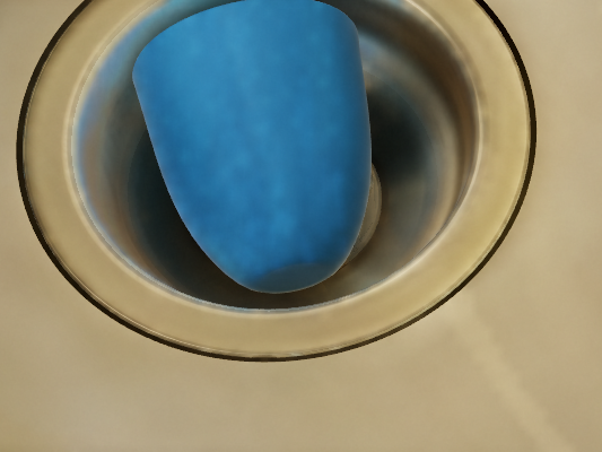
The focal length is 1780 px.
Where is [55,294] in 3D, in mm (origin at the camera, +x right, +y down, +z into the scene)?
(-53, 15, 383)

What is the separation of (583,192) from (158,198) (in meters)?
0.104

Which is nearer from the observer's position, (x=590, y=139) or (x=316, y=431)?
(x=316, y=431)

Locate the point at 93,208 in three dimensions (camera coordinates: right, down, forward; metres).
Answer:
(-0.046, -0.004, 0.398)

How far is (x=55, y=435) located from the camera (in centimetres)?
36.5

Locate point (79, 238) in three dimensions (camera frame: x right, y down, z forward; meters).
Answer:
(-0.048, 0.003, 0.390)

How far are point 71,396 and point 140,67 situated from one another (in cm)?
7.8

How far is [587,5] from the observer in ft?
1.345

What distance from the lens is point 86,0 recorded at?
422mm

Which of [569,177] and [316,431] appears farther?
[569,177]

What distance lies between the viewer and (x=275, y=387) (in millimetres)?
369

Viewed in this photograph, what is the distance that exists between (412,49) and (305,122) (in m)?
0.054

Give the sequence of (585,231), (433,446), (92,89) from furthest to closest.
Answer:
(92,89) → (585,231) → (433,446)

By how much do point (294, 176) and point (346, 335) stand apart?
0.035 m

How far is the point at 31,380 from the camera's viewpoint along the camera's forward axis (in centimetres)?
37.2

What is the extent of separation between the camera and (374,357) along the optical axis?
371 millimetres

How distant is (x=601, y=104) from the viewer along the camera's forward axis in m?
0.397

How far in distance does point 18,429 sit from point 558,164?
0.130 metres

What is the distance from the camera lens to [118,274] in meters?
0.385

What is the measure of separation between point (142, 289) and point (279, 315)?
30mm

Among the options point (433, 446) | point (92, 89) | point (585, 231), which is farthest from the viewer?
point (92, 89)

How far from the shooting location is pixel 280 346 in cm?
37.4
